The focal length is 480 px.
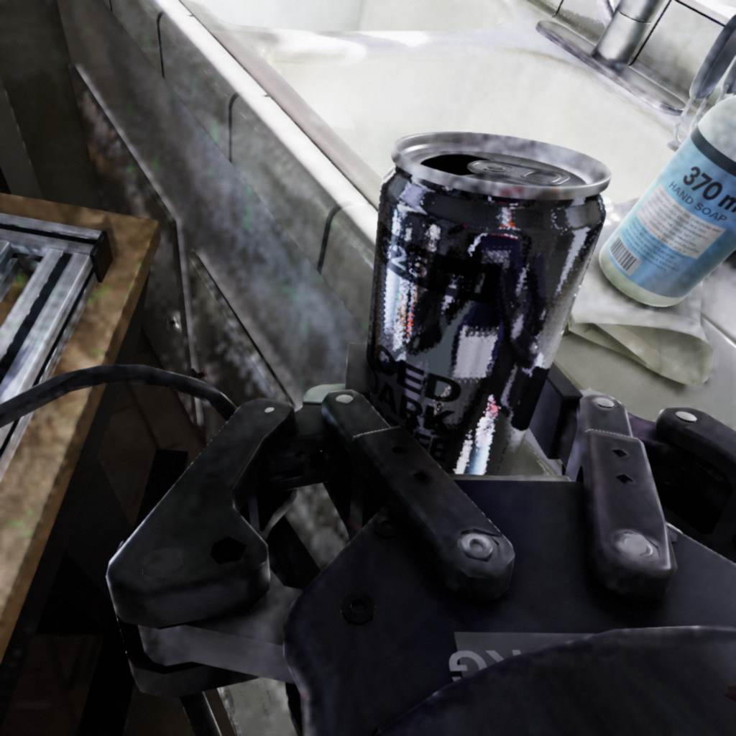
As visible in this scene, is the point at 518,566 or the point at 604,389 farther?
the point at 604,389

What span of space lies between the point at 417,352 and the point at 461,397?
1.7 cm

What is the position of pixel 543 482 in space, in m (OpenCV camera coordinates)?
(0.037, 0.024, 0.101)

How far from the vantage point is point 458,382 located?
125mm

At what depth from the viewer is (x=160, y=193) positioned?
696mm

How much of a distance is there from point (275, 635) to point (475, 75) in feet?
2.412

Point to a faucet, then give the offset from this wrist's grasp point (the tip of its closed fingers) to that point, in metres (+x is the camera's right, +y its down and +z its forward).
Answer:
(570, 39), offset (0.252, -0.451, 0.488)

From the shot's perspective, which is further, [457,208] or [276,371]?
[276,371]

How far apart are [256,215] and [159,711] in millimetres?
903

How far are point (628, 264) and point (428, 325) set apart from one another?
0.893 ft

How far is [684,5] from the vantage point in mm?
612

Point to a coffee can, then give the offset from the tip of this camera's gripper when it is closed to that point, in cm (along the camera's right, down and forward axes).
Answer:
[443,264], offset (-0.9, -2.3, -6.5)

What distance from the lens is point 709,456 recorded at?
0.112 metres

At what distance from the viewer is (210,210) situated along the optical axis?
0.550m

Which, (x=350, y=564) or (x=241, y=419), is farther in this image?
(x=241, y=419)

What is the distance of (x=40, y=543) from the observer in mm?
361

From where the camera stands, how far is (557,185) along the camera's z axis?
109mm

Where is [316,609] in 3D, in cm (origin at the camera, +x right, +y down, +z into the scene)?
(-0.8, 3.6, 7.1)

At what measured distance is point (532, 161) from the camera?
134mm
